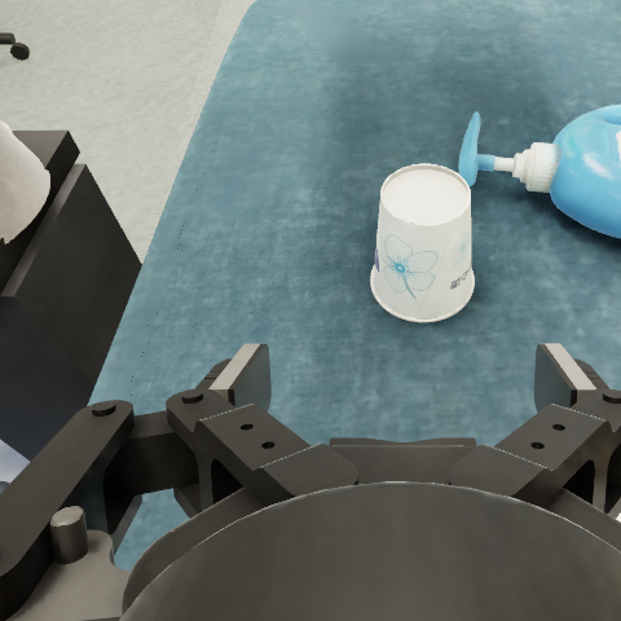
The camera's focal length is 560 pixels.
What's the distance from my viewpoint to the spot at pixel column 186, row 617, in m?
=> Approx. 0.052 m
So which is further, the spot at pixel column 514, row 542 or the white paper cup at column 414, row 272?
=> The white paper cup at column 414, row 272
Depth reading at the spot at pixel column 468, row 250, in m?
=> Approx. 0.334 m
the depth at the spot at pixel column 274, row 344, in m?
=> Approx. 0.369 m
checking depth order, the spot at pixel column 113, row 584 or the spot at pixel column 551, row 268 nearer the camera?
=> The spot at pixel column 113, row 584
